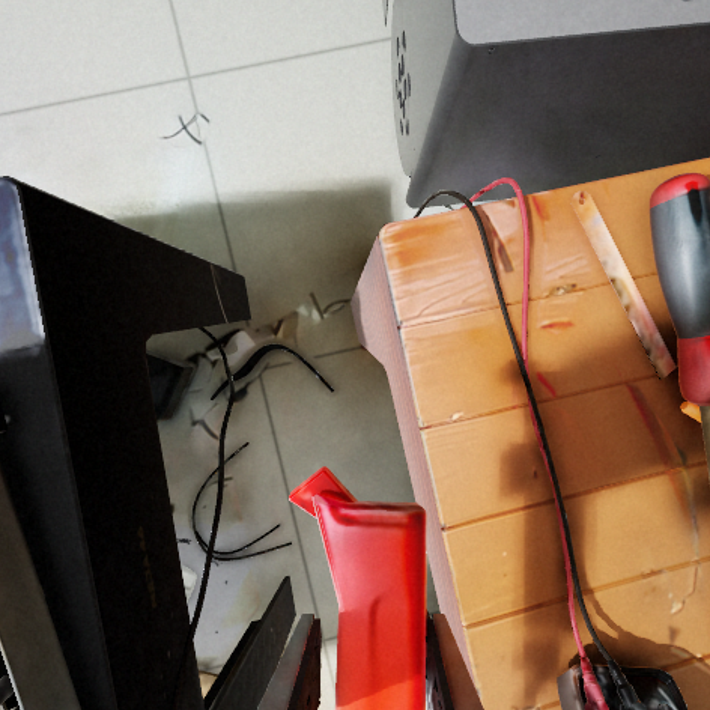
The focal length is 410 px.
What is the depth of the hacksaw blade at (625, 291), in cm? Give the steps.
True size: about 11.6 cm
Opposite edges: (576, 192), (667, 374)
Apparent size = sqrt((667 - 576)^2 + (374 - 192)^2) = 203 px
Distance from the camera = focal length * true size / apparent size = 410 * 11.6 / 203 = 23.4 cm
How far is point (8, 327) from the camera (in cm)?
21.8
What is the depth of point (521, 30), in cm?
24.9
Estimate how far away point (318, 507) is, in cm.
11.7
